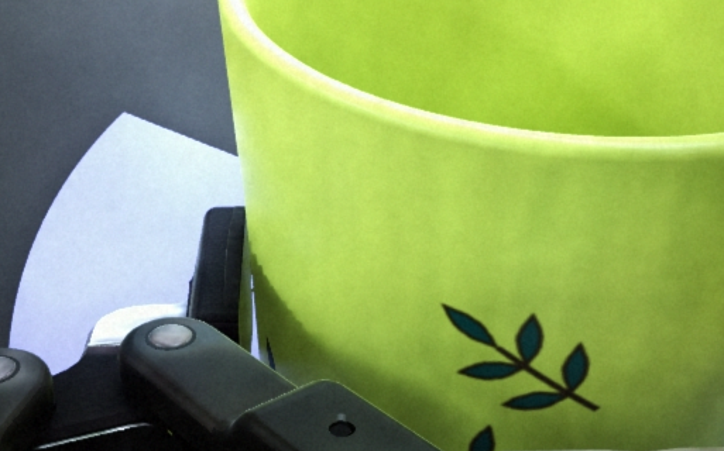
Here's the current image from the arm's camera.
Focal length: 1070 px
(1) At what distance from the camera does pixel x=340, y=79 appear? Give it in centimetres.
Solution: 17.3 centimeters
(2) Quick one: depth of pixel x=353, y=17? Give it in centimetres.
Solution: 17.0 centimeters
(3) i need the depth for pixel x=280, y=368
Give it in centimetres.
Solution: 14.7 centimeters
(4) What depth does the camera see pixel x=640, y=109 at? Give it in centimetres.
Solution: 18.2 centimeters
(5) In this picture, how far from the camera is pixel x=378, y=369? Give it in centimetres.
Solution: 12.8 centimeters
